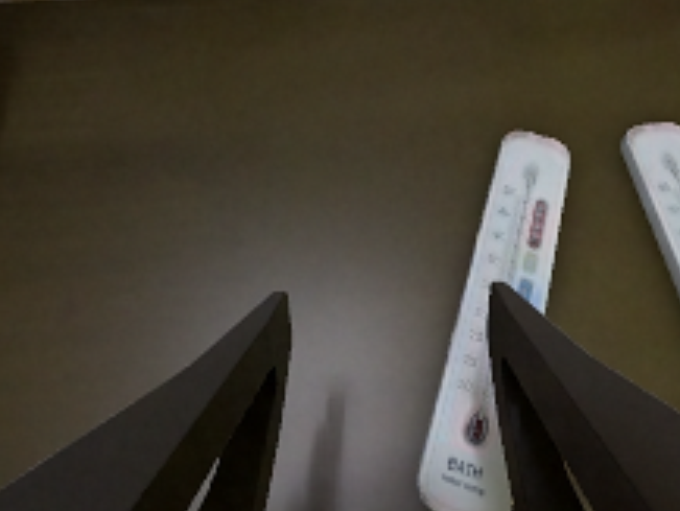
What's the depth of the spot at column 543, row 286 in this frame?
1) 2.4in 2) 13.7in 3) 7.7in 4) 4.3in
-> 3
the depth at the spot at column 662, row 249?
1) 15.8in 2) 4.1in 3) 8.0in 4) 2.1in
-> 3
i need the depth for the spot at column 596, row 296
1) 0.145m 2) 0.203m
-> 2
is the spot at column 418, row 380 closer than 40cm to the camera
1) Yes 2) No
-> 1
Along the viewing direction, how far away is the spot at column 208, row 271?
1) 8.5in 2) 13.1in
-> 1
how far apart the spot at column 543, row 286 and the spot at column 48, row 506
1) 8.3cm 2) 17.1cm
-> 2
